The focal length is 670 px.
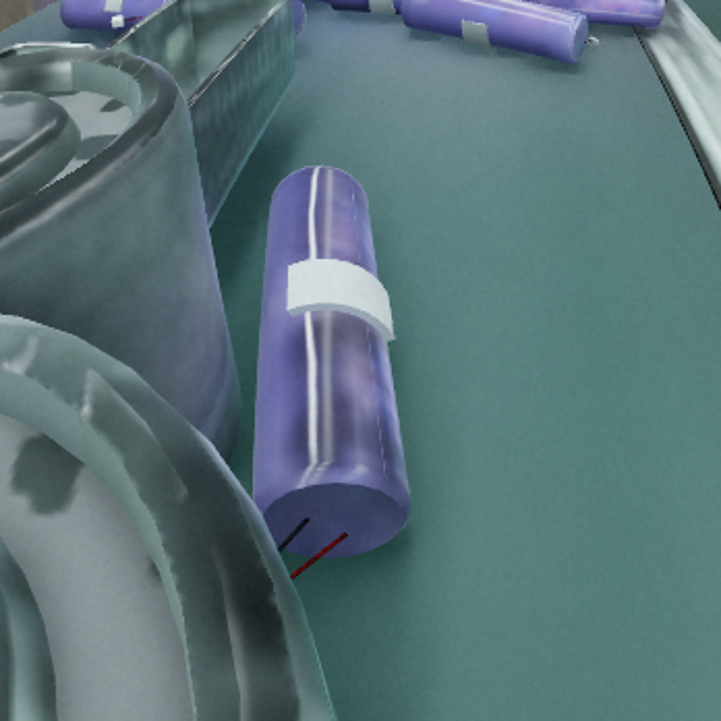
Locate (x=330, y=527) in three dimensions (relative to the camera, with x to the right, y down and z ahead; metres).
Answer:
(-0.004, 0.019, 0.076)

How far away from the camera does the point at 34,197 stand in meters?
0.049

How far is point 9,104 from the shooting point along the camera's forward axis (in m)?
0.066

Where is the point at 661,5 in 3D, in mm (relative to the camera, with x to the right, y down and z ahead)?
(121, -145, 228)

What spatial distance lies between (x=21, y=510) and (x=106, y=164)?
1.25 inches

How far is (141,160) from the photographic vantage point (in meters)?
0.057

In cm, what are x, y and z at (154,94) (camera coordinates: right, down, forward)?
(-2.2, -2.7, 6.3)

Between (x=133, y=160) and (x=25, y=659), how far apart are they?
1.68 inches

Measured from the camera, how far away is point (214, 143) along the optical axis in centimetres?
10.6

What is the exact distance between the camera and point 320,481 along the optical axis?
0.226ft

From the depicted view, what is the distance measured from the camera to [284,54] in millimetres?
144

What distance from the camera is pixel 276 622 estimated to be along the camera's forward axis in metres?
0.026

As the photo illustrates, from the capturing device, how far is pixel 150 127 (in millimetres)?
59

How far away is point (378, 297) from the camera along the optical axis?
0.304ft

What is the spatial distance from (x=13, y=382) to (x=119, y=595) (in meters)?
0.015

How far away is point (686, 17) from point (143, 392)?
0.327 m
